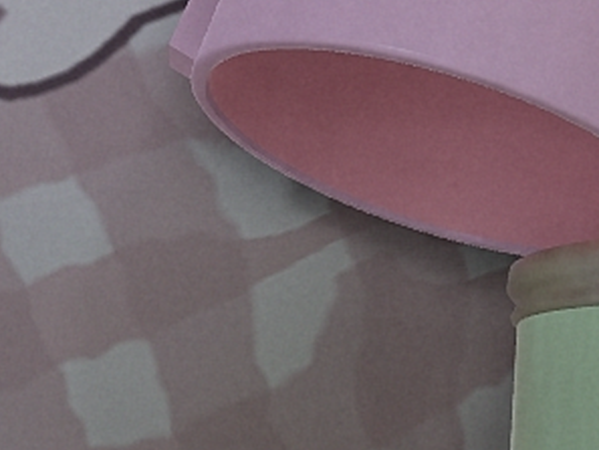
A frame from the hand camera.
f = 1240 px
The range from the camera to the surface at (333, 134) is 16.9 cm.
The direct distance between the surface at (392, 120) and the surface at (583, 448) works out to 6.6 cm.
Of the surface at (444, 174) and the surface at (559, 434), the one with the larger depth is the surface at (444, 174).
